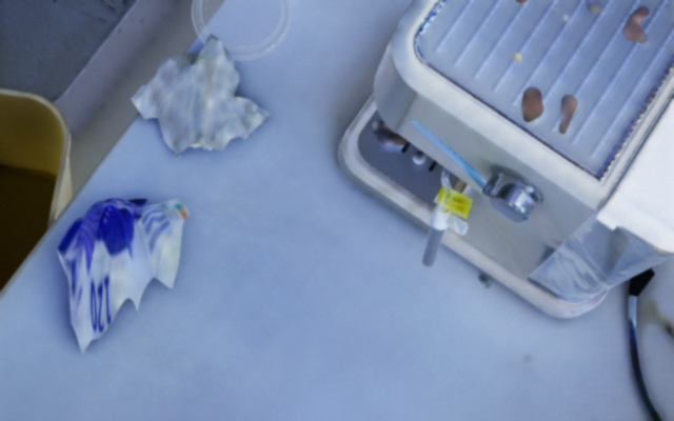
### Which one's further back, the spot at pixel [601, 128] or the large crumpled sheet near [199, 107]?
The large crumpled sheet near [199, 107].

### Depth comparison between the spot at pixel [84, 254] and the spot at pixel [635, 17]: which is farther?
The spot at pixel [84, 254].

### Is it more than 300 cm from the camera to the spot at pixel [24, 149]?
No.

### Distance of the spot at pixel [428, 49] from the lens?
89.9 cm.

### Could you estimate how far the spot at pixel [213, 140] is from the camera?
113.5 cm.

### How far does the camera sit from the spot at pixel [179, 236]?
110.4 cm.

### Can you estimate how far the large crumpled sheet near [199, 107] is from the spot at pixel [84, 254]?
16.1 cm.

